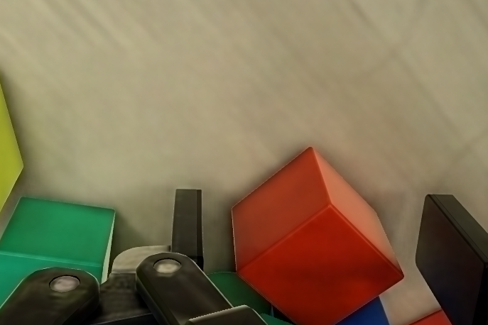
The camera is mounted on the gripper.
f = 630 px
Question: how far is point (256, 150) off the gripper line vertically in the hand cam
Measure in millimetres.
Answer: 18 millimetres up

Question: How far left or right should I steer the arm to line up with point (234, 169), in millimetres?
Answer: 20 millimetres to the left

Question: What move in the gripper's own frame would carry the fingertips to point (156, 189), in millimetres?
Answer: 41 millimetres to the left, 5 millimetres up, 7 millimetres forward

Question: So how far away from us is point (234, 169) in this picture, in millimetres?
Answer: 172 millimetres

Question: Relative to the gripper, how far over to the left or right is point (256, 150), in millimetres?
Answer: 14 millimetres to the left

